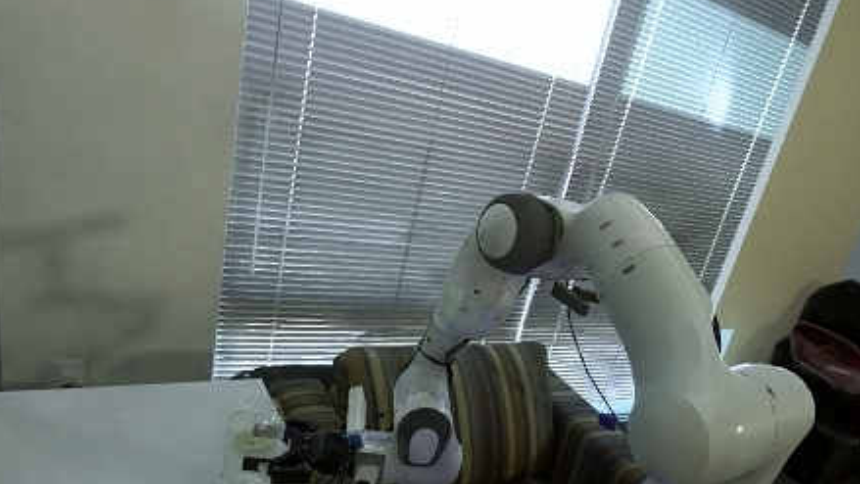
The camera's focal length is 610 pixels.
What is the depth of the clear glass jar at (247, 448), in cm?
91.5
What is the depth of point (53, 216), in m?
1.36
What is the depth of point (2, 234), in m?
1.32
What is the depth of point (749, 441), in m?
0.57
